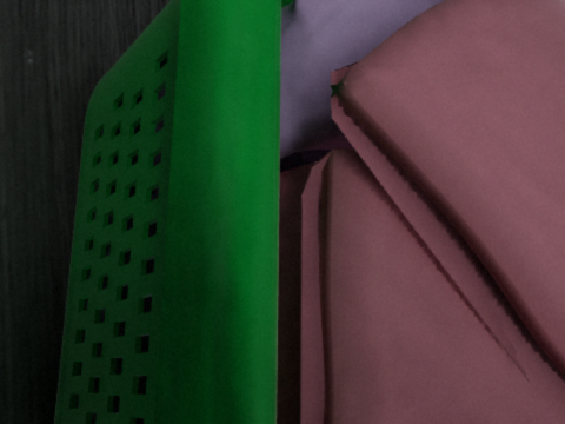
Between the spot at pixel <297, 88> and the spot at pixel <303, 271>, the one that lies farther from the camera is the spot at pixel <297, 88>.
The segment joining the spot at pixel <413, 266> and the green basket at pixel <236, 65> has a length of 4.4 cm.
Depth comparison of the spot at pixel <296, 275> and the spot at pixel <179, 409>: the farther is the spot at pixel <296, 275>.
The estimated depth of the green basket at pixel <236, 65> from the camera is 9.0 cm.
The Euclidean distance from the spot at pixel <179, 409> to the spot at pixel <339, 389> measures 3.4 cm.
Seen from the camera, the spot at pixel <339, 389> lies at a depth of 10.2 cm.
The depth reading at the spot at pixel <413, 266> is 10.6 cm.
